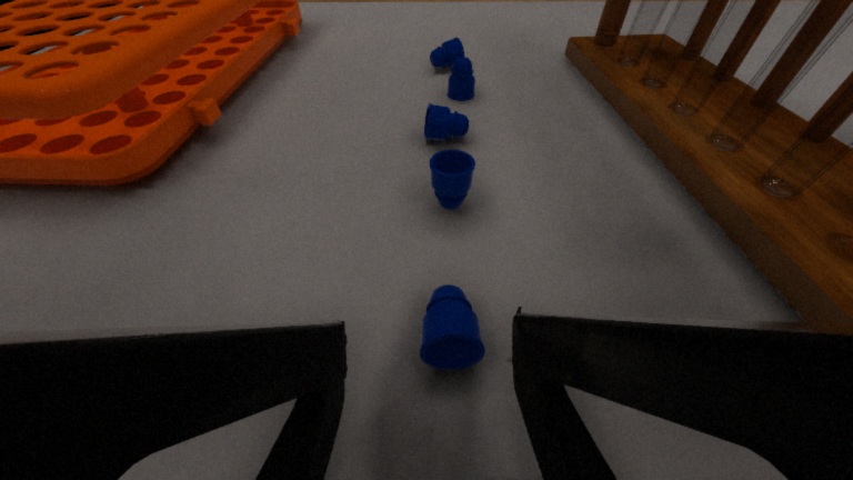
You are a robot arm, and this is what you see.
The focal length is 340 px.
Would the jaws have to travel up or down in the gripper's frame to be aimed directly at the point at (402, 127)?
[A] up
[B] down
[A]
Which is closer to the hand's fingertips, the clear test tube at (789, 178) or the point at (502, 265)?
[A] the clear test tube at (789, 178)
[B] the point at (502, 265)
[B]
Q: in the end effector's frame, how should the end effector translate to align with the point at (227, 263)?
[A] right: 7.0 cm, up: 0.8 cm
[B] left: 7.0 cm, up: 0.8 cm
[B]
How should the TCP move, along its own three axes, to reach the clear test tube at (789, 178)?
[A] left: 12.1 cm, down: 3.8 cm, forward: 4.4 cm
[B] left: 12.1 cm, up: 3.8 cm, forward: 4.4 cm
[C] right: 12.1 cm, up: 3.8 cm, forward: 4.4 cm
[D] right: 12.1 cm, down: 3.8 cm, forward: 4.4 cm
[C]
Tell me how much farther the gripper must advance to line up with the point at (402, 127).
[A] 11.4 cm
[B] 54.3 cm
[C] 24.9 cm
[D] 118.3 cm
[A]
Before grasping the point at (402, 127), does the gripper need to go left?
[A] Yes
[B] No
[A]
